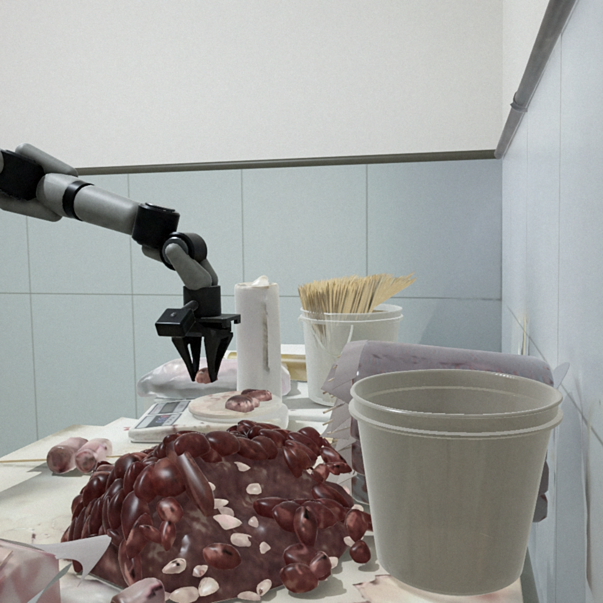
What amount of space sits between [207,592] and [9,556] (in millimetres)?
154

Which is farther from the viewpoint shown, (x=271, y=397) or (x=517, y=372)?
(x=271, y=397)

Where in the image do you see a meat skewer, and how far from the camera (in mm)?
(81, 454), 814 mm

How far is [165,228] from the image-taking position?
957 millimetres

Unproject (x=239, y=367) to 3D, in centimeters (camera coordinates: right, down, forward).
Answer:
(-10.7, 11.6, 111.9)

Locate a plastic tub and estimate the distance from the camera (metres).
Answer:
(440, 523), 0.511 metres

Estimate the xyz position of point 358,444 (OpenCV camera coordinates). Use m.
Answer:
(0.063, 0.158, 0.708)

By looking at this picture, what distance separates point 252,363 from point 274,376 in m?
0.045

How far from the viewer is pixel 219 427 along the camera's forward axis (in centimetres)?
93.5

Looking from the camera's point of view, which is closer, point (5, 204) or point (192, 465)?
point (192, 465)

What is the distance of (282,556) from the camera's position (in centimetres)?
55.4

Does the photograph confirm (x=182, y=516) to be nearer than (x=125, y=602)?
No

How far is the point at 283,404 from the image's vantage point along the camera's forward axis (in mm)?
1045

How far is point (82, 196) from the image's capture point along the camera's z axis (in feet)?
3.320

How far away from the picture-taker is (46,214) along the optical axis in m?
1.056

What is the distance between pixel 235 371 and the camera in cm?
119.9

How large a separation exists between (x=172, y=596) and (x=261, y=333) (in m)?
0.610

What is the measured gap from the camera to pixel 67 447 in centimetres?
81.5

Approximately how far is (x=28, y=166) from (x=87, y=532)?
670 millimetres
